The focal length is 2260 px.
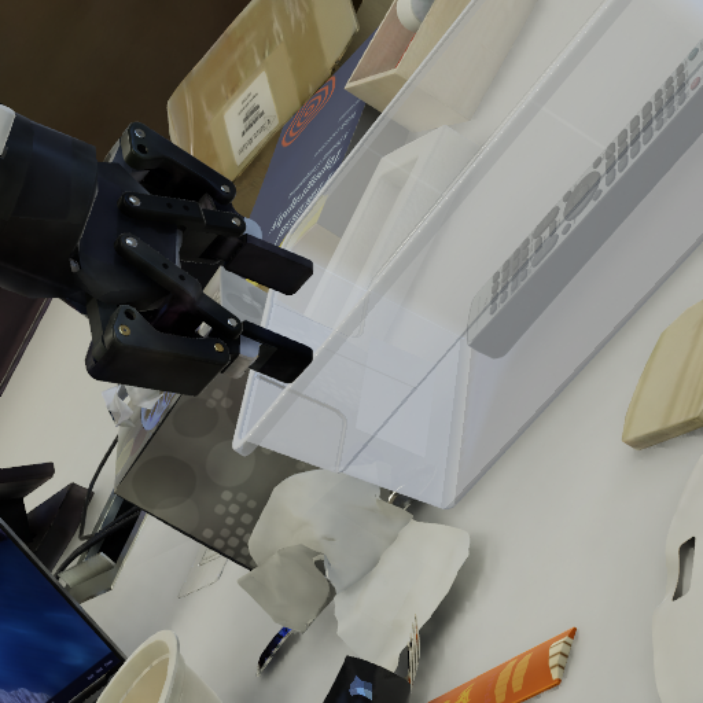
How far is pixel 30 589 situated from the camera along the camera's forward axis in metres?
1.544

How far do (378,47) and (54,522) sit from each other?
57.1 centimetres

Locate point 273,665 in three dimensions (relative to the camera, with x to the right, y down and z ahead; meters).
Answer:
(-0.044, 0.177, 1.274)

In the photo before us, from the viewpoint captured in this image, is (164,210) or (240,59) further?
(240,59)

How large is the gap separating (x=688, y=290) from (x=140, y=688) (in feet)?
1.502

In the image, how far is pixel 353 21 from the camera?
1791mm

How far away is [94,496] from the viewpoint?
1990 millimetres

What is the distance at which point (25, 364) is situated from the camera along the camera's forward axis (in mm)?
2822

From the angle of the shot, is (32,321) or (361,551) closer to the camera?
(361,551)

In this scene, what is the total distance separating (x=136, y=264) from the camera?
3.239 ft

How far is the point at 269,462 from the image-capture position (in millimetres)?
1246

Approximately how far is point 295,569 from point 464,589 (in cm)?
13.3

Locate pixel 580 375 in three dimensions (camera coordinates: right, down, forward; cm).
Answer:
(11.0, 1.2, 108.8)

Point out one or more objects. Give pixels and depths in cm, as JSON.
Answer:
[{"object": "crumpled white paper", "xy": [309, 544], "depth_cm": 115.8}, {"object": "orange wrapped chopsticks", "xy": [548, 670], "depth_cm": 92.8}]

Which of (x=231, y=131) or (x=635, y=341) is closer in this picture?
(x=635, y=341)

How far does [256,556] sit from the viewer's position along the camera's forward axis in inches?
47.54

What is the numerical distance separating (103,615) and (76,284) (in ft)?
2.552

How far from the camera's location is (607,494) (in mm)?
981
